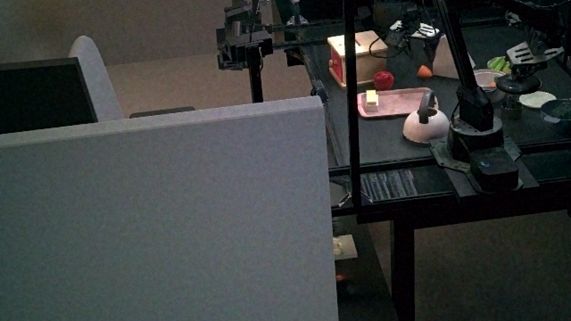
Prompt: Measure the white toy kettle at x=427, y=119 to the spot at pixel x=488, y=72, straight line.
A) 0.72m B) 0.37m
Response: B

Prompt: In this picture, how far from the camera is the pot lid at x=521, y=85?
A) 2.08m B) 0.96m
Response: A

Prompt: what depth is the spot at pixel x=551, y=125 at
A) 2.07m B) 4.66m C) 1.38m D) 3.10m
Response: A

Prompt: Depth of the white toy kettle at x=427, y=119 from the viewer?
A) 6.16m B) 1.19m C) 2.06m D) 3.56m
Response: C

